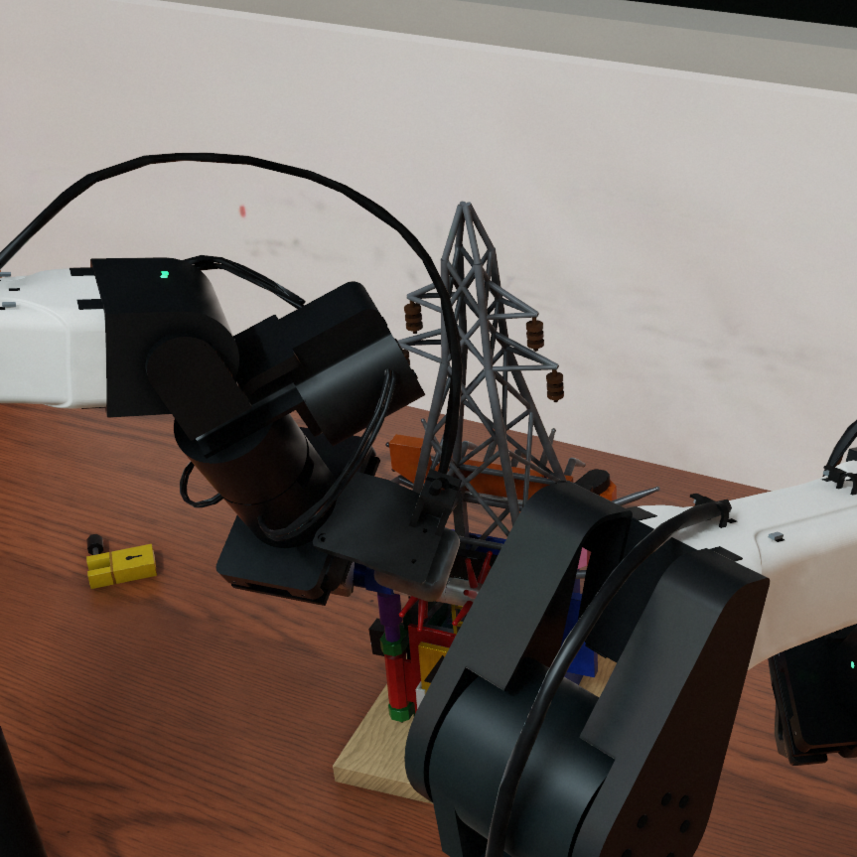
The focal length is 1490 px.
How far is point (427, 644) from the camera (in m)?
1.020
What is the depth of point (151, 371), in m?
0.732
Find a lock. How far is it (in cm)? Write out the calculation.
Location: (126, 563)
Opposite edges: (87, 562), (153, 552)
Span in pixels = √((153 − 87)² + (562 − 552)²) = 67 px
Real span ≈ 5.6 cm
Distance from the camera = focal length × real span / span in pixels = 1490 × 5.6 / 67 = 124.5 cm
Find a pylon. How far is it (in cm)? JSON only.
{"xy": [508, 364], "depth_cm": 98.4}
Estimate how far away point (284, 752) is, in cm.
111.6
